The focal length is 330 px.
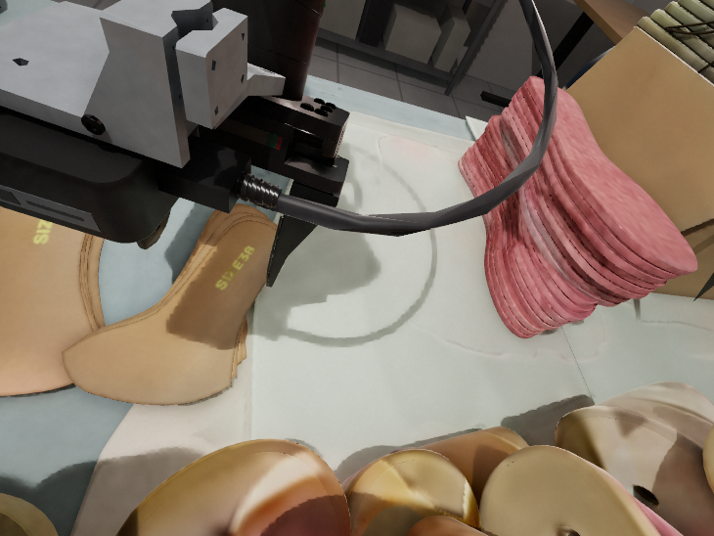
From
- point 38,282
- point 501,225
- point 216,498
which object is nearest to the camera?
point 216,498

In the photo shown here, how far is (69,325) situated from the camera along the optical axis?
0.649 ft

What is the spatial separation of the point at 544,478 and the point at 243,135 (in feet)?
0.56

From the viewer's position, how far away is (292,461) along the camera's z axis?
10.7cm

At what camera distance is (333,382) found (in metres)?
0.23

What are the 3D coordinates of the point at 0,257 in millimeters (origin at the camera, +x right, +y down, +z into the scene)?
(-221, -6, 206)

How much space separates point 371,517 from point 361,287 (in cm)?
17.7

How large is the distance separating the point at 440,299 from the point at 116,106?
27.0cm

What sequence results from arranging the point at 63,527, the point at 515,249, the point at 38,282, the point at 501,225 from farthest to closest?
1. the point at 501,225
2. the point at 515,249
3. the point at 38,282
4. the point at 63,527

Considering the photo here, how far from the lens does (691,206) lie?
0.940 ft

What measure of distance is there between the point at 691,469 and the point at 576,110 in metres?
0.33

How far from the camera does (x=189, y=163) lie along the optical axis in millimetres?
86

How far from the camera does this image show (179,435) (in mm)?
189

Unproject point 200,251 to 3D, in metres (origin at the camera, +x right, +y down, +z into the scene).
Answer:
(-0.116, -0.012, 0.247)

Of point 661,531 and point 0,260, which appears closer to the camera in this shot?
point 661,531

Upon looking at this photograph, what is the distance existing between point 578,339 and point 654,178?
6.67 inches

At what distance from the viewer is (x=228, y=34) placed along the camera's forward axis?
6.2 centimetres

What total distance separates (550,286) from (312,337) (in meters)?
0.20

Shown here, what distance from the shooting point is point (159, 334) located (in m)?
0.21

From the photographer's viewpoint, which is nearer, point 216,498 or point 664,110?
point 216,498

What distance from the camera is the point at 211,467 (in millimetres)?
99

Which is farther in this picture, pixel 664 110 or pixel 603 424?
pixel 664 110

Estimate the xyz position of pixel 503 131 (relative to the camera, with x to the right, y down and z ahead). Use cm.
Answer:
(16.5, -15.4, 37.4)
